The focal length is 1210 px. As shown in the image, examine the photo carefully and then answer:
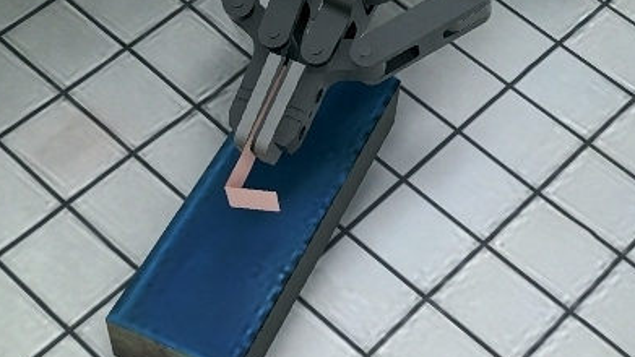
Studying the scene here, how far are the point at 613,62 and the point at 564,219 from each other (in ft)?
0.317

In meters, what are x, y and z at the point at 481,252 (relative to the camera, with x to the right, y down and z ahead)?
(0.071, 0.032, 0.518)

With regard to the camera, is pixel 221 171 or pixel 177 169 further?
pixel 177 169

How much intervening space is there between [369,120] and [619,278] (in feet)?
0.417

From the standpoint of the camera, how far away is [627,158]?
1.798ft

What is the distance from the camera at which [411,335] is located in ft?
1.620

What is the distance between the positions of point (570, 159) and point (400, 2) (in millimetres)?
118

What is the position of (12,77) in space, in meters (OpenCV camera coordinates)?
(-0.139, -0.046, 0.559)

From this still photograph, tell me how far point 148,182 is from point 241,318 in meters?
0.099

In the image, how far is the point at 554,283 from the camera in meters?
0.511

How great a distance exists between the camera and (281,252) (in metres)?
0.475

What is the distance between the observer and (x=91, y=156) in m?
0.536

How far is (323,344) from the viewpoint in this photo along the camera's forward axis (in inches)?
19.27

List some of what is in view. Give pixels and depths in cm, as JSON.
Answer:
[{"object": "pink paper strip", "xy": [237, 200], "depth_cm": 45.7}]

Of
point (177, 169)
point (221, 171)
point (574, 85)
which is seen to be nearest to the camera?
point (221, 171)

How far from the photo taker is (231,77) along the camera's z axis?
1.853ft

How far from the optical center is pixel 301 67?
0.458 metres

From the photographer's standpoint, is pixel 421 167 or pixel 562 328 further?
pixel 421 167
